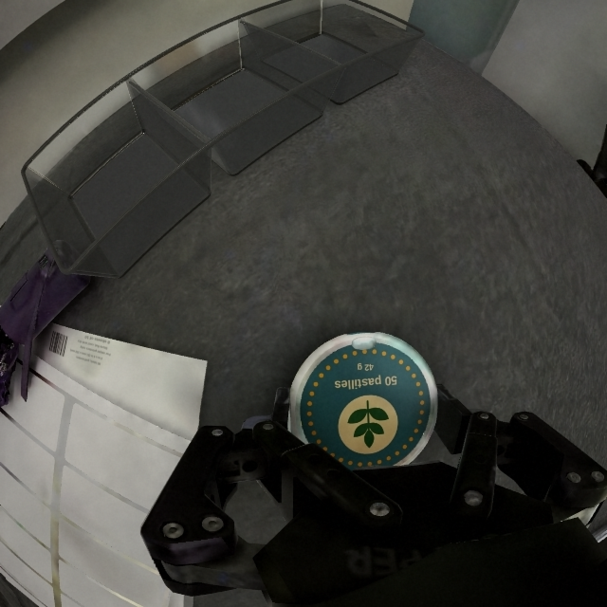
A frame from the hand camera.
Please tell me the depth of the clear organizer at <281, 77> as seen from the camera. (Unit: centimetres) -> about 20.9 centimetres
How much farther from the viewer is the spot at pixel <499, 116> than the spot at pixel <522, 416>? (Unit: centimetres) -> about 12.8 centimetres
is the spot at pixel <219, 427> nearer to camera compared to the spot at pixel <570, 261>
(Y/N) -> Y
Is the spot at pixel <196, 464> more remote from the camera than the spot at pixel <129, 270>? (Y/N) -> N
